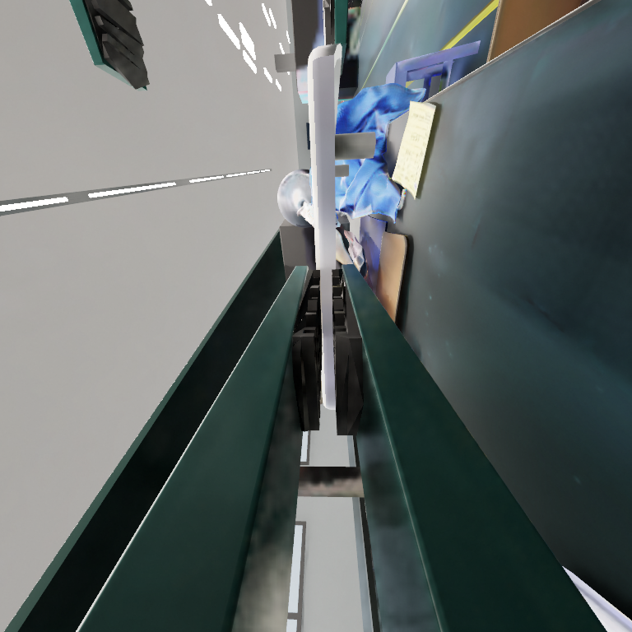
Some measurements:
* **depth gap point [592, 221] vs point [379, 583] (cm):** 9.6
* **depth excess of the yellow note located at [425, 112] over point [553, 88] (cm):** 16.6
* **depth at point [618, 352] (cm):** 11.4
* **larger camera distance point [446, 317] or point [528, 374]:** point [446, 317]
